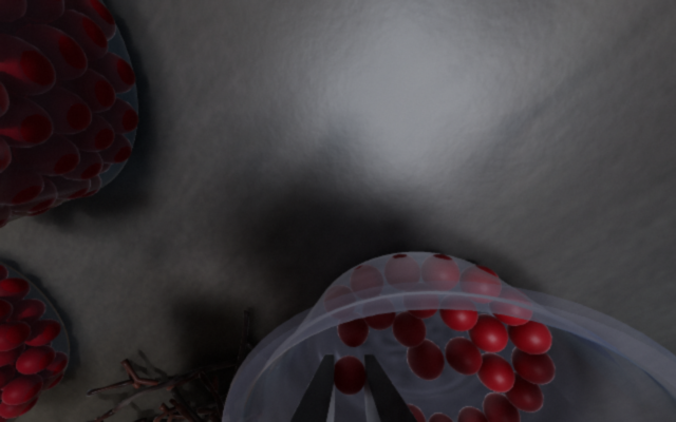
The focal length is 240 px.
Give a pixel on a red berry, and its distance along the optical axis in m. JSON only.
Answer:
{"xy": [424, 364], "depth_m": 0.092}

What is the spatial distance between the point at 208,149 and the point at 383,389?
10.9 cm

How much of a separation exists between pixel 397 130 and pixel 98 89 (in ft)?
0.32

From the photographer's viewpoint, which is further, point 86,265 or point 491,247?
point 86,265

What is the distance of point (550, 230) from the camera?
0.09 meters

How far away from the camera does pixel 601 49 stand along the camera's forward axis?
0.233ft

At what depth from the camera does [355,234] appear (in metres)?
0.10

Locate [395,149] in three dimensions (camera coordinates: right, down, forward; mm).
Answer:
(21, -22, 88)

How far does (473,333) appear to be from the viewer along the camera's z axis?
8.9cm

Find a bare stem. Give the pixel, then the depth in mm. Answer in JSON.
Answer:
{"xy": [131, 376], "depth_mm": 136}

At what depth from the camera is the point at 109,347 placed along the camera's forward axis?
141 mm

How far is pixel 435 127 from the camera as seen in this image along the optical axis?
0.274ft

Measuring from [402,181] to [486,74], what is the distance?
0.04 m

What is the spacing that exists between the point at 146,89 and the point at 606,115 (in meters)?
0.16

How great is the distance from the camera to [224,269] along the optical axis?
0.11 meters

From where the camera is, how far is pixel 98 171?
0.09 m

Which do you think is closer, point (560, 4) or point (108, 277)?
point (560, 4)

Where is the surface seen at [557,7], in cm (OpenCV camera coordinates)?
(6.3, -5.8, 7.0)
